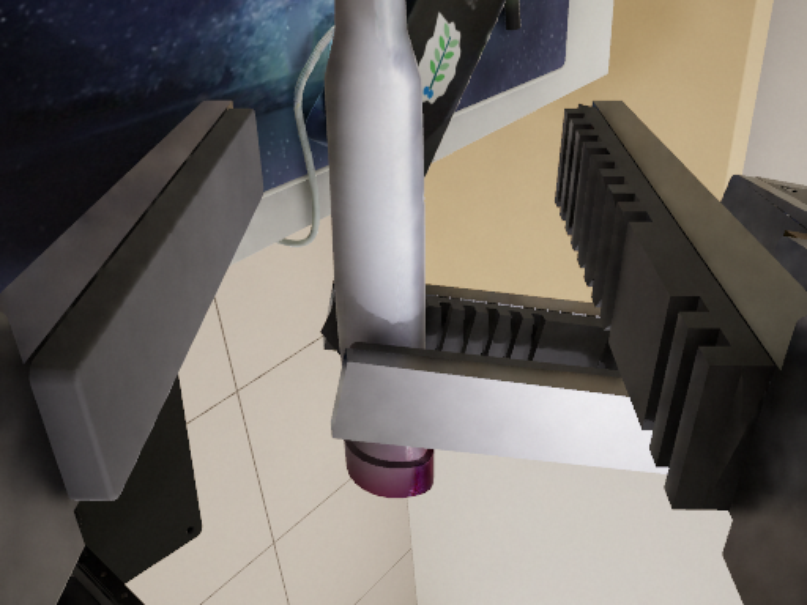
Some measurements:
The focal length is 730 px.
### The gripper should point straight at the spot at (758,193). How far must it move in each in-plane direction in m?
right: 0.086 m / down: 0.040 m

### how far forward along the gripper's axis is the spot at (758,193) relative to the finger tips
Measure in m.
0.085 m

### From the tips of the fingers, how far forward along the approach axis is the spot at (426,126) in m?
0.317 m

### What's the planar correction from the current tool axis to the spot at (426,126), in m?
right: 0.004 m / down: 0.098 m

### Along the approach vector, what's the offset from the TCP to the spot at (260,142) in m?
0.267 m

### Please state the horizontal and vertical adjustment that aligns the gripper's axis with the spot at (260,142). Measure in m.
left: 0.079 m / down: 0.091 m

